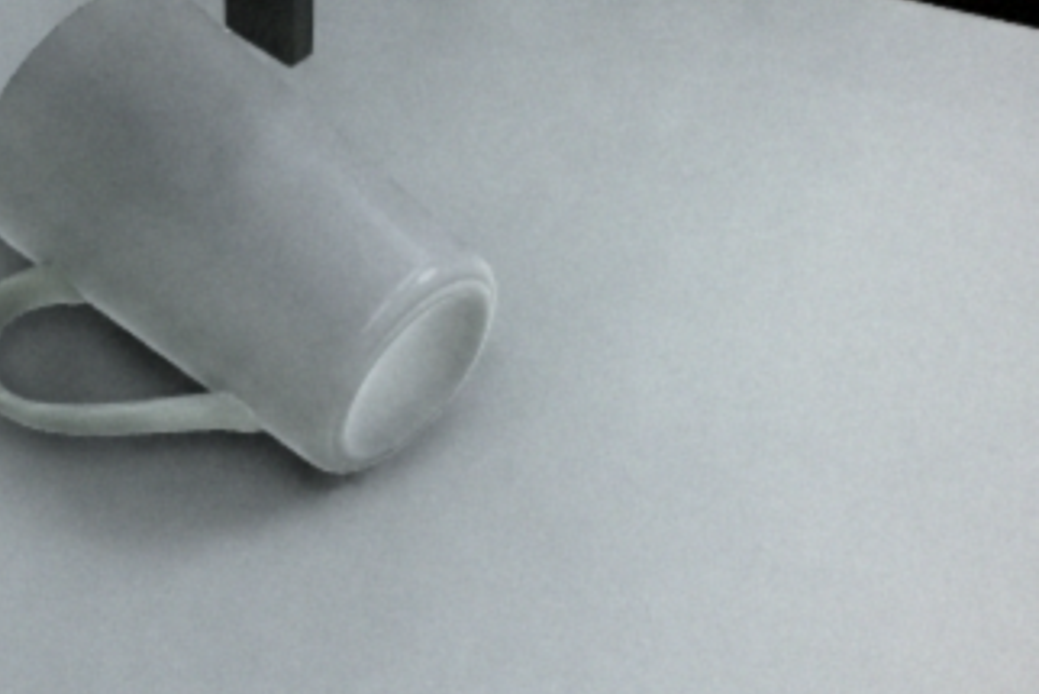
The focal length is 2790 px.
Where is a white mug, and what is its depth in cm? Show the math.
Position in the image: (79, 163)
Edge pixels: (58, 431), (332, 123)
Size in pixels = √((332 - 58)² + (431 - 123)²) = 412 px
Physical size ≈ 10.9 cm
Distance = focal length · physical size / size in pixels = 2790 · 10.9 / 412 = 73.8 cm
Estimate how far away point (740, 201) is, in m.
0.825
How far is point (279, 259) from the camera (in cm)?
70.9
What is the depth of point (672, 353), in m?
0.781
